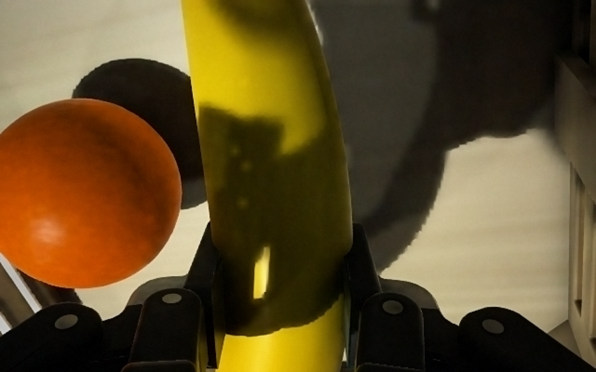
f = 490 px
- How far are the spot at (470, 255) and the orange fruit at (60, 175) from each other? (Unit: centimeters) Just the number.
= 16.3
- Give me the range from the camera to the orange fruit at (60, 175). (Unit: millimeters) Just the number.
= 156
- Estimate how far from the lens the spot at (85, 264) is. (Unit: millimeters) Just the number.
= 165
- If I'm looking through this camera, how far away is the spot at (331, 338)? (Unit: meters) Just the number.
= 0.125
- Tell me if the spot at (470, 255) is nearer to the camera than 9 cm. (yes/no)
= No
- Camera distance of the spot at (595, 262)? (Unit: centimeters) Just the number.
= 16.9
